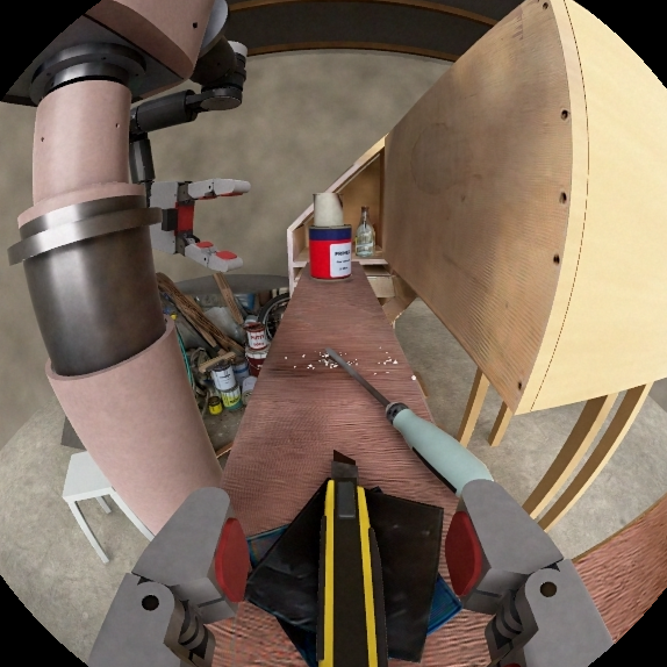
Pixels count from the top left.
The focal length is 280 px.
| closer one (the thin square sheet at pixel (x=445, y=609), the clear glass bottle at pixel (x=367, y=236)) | thin square sheet |
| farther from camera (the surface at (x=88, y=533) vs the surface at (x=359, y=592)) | surface at (x=88, y=533) |
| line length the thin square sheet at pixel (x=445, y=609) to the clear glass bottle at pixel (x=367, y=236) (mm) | 1004 |
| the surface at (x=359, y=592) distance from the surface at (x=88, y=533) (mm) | 1017 |
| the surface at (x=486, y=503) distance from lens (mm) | 82 |
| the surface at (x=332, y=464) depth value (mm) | 174 |
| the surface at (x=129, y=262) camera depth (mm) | 186 |
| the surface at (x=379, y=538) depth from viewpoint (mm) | 132 |
